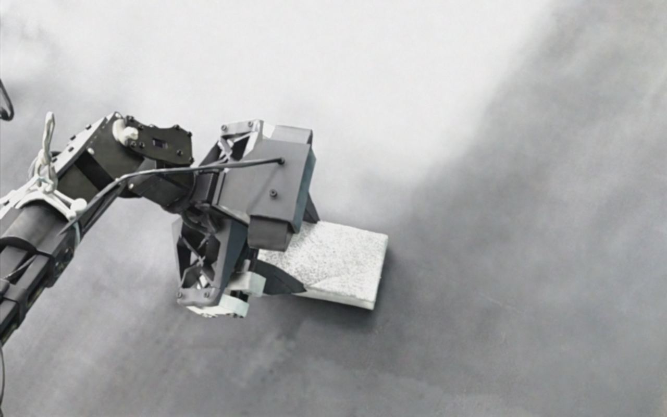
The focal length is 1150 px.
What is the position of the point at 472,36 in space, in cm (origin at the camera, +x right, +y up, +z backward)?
(12.4, 15.3, -102.7)

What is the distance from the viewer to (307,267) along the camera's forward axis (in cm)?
93.2

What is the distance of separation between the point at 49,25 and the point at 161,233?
0.716 ft

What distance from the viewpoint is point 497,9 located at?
1.035 m

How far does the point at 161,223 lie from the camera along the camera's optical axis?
3.175 ft

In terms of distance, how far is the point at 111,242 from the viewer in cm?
96.2

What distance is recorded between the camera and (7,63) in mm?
1006

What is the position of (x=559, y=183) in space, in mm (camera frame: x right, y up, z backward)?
(194, 22, -988)

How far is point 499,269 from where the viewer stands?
3.163 feet

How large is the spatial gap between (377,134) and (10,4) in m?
0.347

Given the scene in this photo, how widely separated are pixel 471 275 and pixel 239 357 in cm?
20.4

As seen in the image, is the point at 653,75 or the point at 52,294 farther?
the point at 653,75

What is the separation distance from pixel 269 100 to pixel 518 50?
0.225m

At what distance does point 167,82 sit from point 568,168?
35.5 cm

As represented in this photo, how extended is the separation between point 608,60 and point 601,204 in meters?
0.135

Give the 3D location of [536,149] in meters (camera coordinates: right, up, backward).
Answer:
(0.176, 0.051, -0.995)

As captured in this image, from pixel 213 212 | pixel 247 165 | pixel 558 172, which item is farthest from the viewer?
pixel 558 172

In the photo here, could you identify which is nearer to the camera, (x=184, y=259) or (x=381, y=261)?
(x=184, y=259)

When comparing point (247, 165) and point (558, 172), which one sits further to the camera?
point (558, 172)

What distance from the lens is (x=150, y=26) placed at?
1.023 m

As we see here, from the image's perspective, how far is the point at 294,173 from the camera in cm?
77.4

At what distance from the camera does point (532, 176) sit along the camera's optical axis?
0.988 meters

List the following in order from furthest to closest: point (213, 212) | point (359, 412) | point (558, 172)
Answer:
point (558, 172), point (359, 412), point (213, 212)
